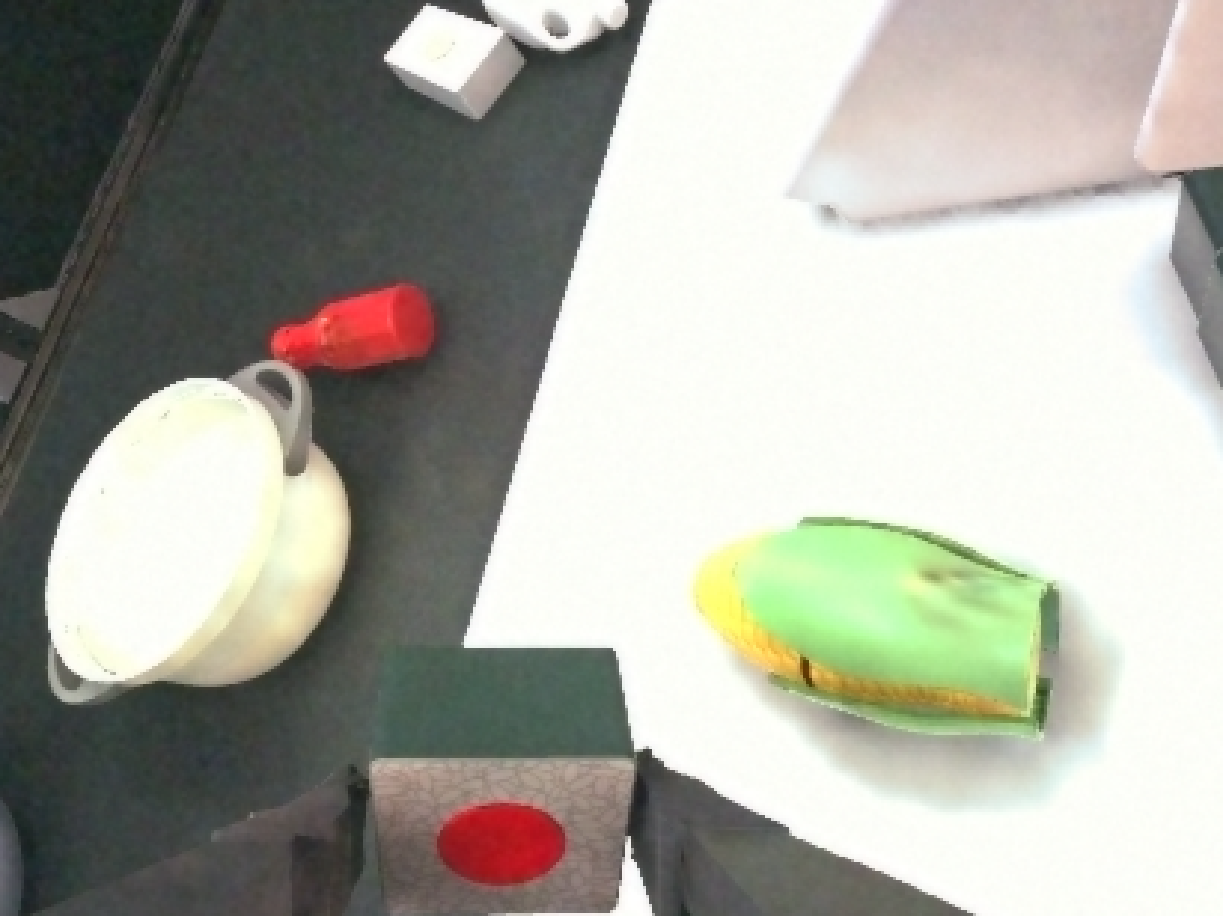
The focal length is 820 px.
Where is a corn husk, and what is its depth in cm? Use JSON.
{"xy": [807, 587], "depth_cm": 18.3}
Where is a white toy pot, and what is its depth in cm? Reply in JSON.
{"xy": [221, 501], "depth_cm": 37.4}
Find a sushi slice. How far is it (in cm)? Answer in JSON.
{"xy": [519, 825], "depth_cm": 11.6}
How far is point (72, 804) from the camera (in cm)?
35.1
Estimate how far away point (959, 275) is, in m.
0.237
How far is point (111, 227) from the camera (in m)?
0.540
